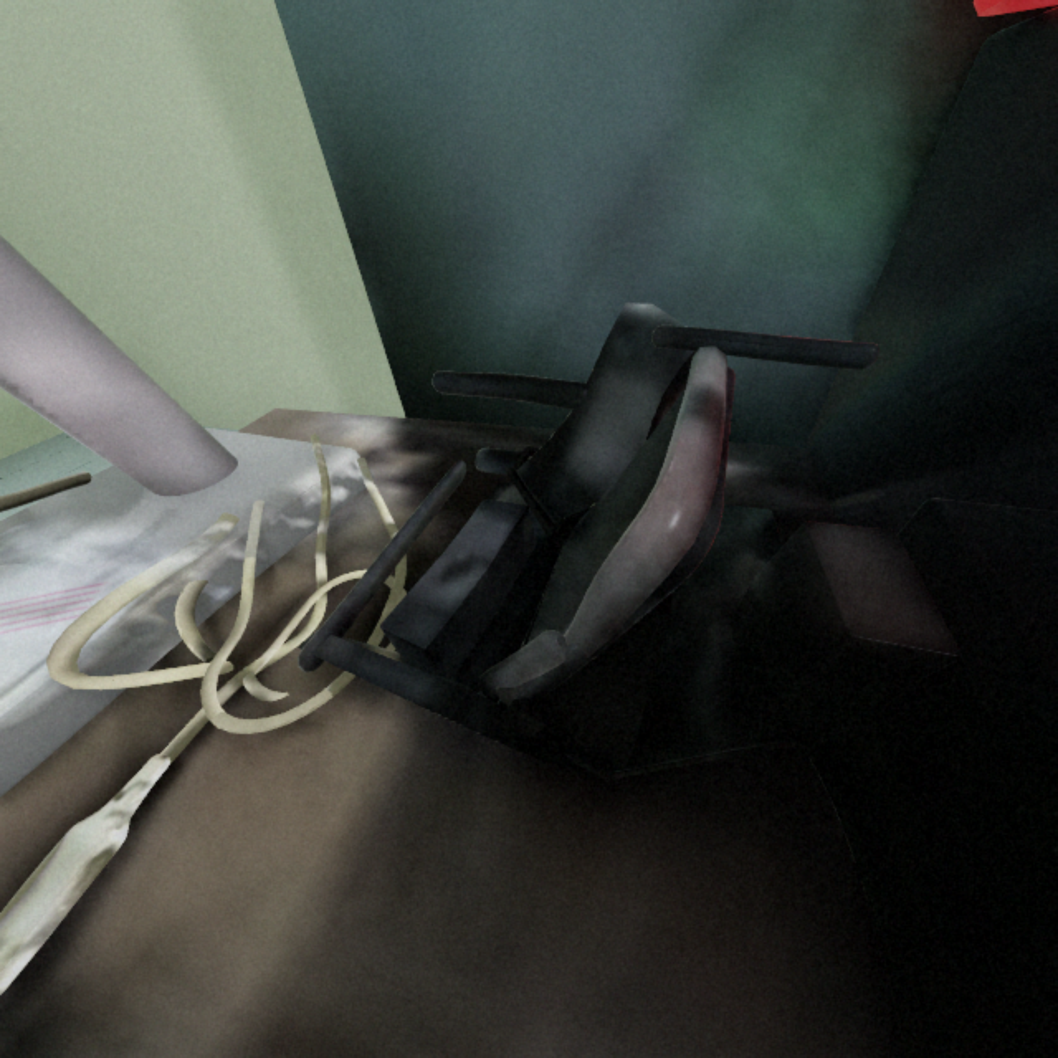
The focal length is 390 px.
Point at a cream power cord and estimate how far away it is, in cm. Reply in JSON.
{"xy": [48, 886], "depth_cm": 10.4}
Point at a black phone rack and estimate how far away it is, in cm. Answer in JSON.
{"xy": [812, 600], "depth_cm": 9.8}
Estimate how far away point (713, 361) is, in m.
0.076
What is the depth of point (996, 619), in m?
0.074
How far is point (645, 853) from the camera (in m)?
0.107
